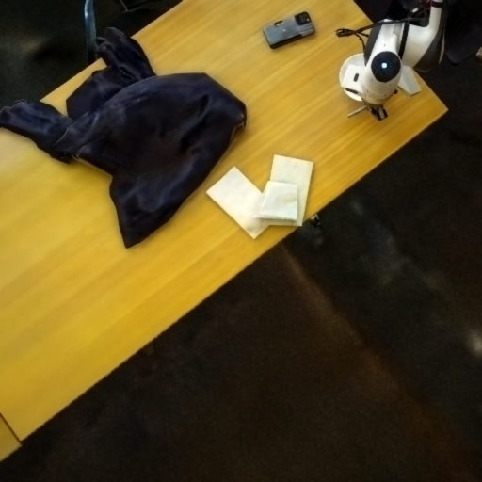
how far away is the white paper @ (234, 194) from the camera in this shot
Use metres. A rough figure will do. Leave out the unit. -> 2.1
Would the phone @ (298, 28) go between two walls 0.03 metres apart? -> no
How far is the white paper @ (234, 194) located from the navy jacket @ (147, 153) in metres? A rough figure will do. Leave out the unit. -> 0.3
